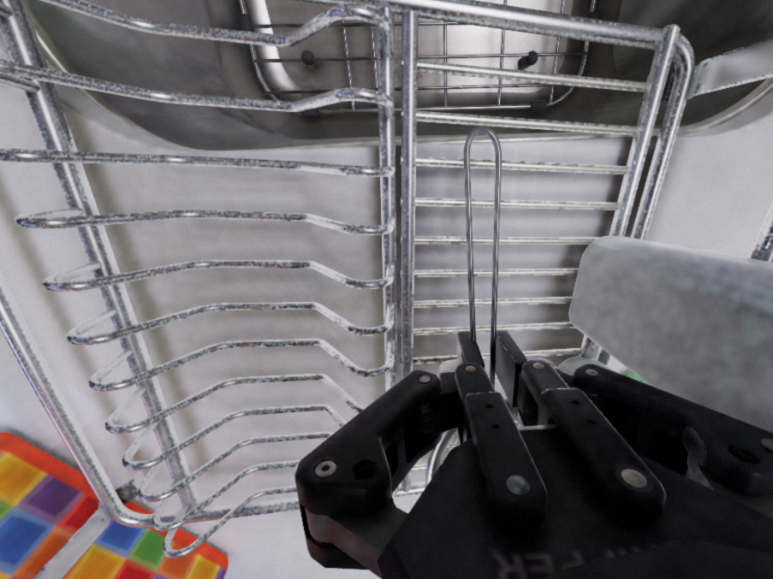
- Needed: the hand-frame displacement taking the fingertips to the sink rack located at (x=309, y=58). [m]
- Left: 0.137 m; up: 0.211 m; forward: 0.226 m
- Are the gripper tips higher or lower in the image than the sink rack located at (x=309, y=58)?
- Lower
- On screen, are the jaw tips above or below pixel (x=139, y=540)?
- Above
